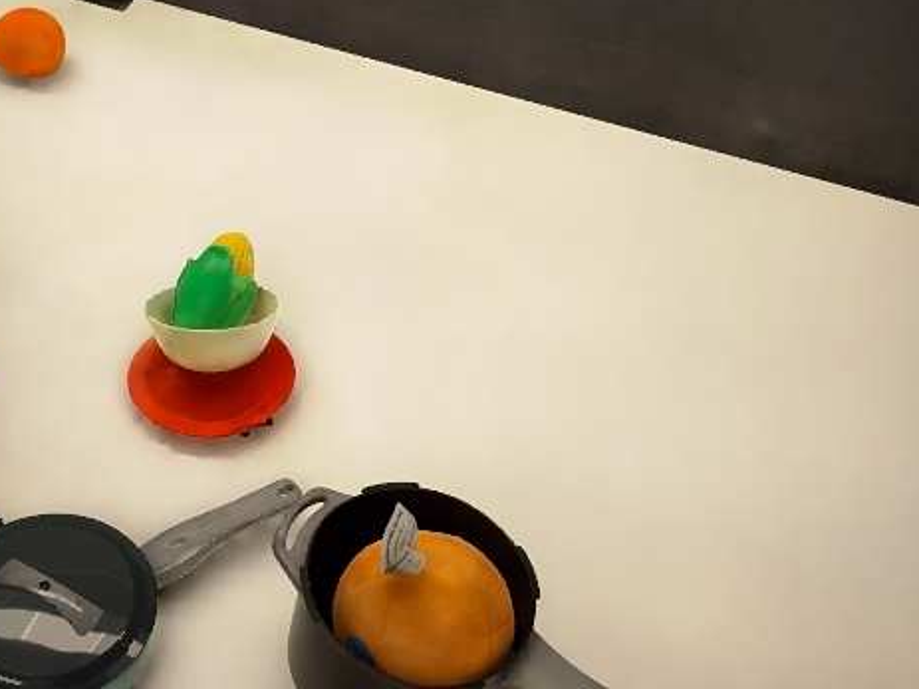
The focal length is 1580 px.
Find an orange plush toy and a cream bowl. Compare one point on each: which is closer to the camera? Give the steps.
Orange plush toy: at (431, 626), depth ≈ 71.8 cm
Cream bowl: at (181, 348), depth ≈ 91.9 cm
Comparison: 71.8 < 91.9
Closer: orange plush toy
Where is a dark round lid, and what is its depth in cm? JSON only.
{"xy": [46, 606], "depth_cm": 80.3}
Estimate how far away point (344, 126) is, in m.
1.140
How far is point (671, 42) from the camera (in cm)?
172.0
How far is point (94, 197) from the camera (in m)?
1.079
